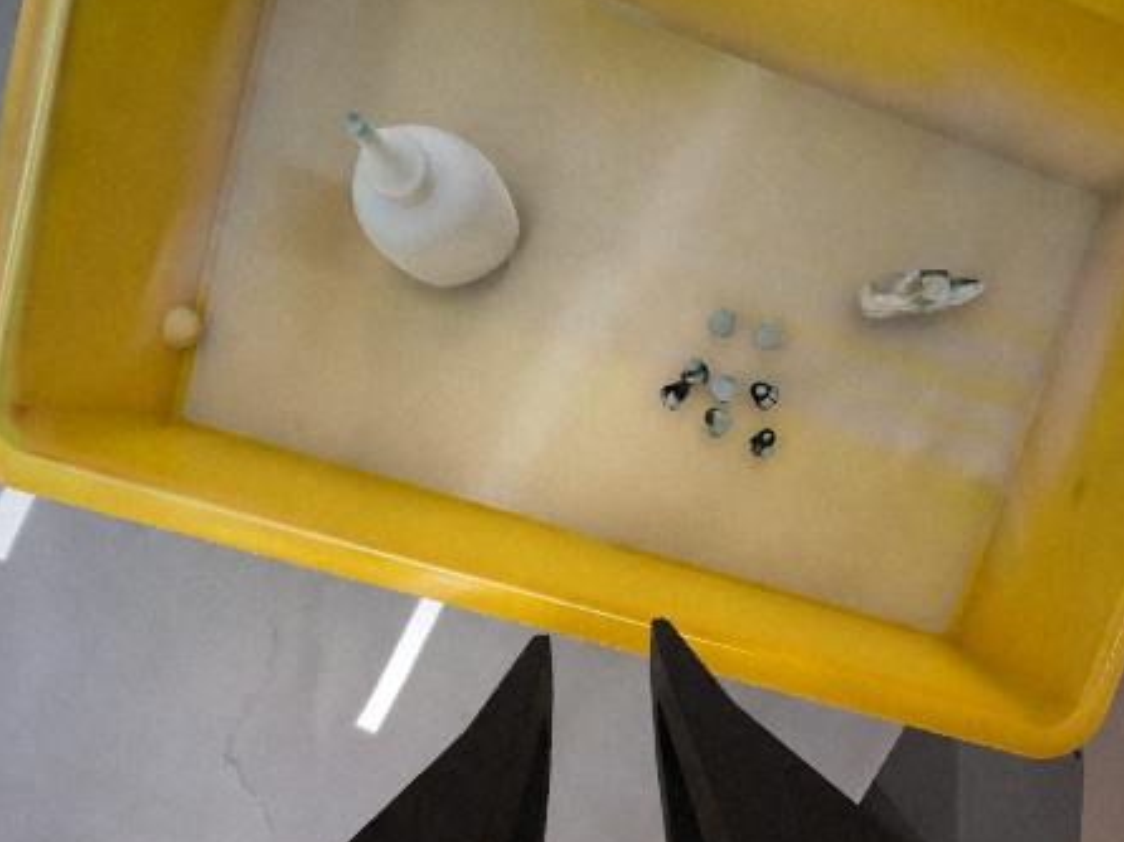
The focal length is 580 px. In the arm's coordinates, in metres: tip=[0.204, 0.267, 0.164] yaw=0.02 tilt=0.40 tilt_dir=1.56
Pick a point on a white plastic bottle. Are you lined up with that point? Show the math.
White plastic bottle: pixel (432, 228)
Where the gripper would land: (596, 530)
Error right in the image ≈ -0.046 m
Error up in the image ≈ 0.102 m
Image right, in the arm's axes = (cos(yaw), sin(yaw)) = (cos(0.02), sin(0.02)) = (1.000, 0.020)
Image up, in the arm's axes = (-sin(yaw), cos(yaw)) = (-0.020, 1.000)
Move = error right * image right + error up * image up = -0.046 * (1.000, 0.020) + 0.102 * (-0.020, 1.000) = (-0.048, 0.101) m
Goal = tip + move = (0.204, 0.267) + (-0.048, 0.101) = (0.156, 0.368) m
Distance to move = sqrt((-0.048)^2 + 0.101^2) = 0.112 m
Lined up (within 0.02 m)? 0.112 >= 0.02, so no
